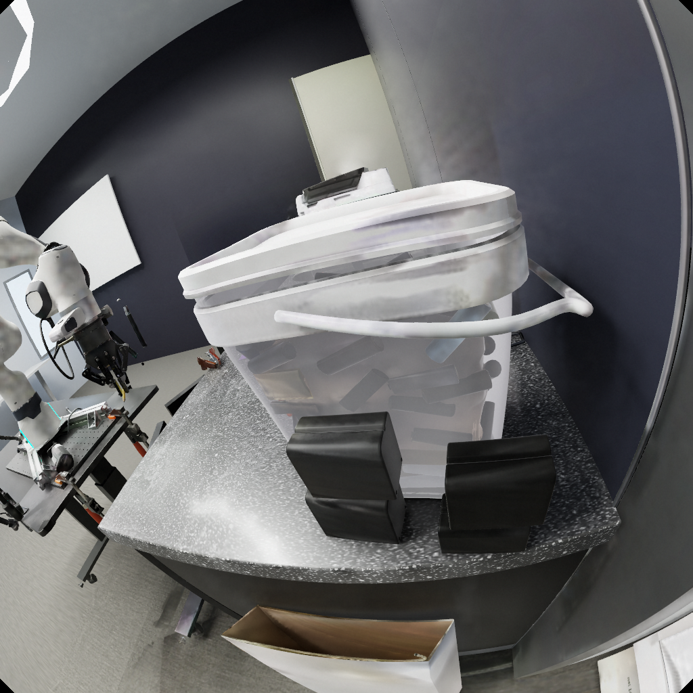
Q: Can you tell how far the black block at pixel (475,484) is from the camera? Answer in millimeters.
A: 175 millimeters
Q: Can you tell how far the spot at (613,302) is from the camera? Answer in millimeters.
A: 183 millimeters
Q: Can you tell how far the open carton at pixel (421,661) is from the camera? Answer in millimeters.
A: 270 millimeters
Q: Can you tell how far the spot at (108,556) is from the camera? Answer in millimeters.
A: 1196 millimeters
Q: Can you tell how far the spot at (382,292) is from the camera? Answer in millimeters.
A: 155 millimeters
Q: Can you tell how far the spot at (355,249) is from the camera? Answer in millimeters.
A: 150 millimeters
